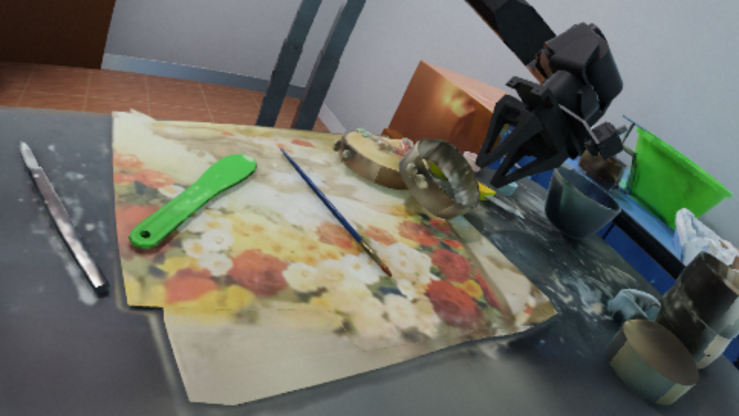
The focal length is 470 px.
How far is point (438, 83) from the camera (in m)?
1.50
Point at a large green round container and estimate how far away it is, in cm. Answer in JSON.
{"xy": [675, 173], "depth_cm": 103.4}
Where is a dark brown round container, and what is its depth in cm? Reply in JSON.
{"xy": [692, 308], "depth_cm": 47.4}
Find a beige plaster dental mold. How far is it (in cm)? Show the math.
Pixel: (364, 155)
Edge pixels: (367, 180), (377, 134)
Size in the image = sqrt((377 - 367)**2 + (180 - 134)**2) = 47 px
Real size ~ 5.0 cm
Depth = focal length * real size / size in the image = 470 * 5.0 / 47 = 50.0 cm
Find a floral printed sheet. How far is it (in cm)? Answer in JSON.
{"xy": [288, 283], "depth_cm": 29.5}
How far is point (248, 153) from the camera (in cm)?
40.7
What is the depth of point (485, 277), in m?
0.43
